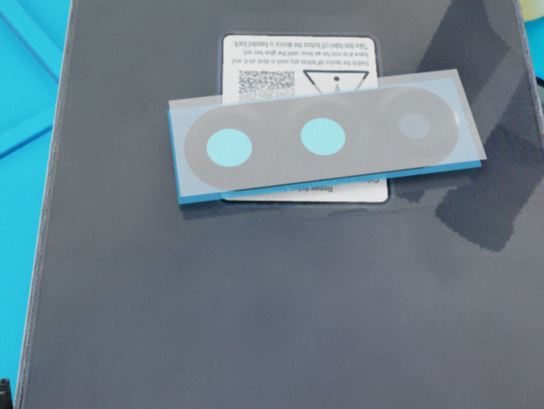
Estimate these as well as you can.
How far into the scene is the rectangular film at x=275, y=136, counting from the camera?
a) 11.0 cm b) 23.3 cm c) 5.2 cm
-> a) 11.0 cm
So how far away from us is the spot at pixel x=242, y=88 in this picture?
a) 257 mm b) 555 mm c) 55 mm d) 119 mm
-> d) 119 mm
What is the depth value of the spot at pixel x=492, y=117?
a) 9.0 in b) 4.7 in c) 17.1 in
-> b) 4.7 in
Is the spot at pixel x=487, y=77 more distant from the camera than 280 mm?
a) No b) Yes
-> a) No
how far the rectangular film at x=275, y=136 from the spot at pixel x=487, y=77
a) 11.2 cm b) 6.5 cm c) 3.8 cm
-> c) 3.8 cm
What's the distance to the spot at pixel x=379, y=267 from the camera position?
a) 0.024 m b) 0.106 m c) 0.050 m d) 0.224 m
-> b) 0.106 m
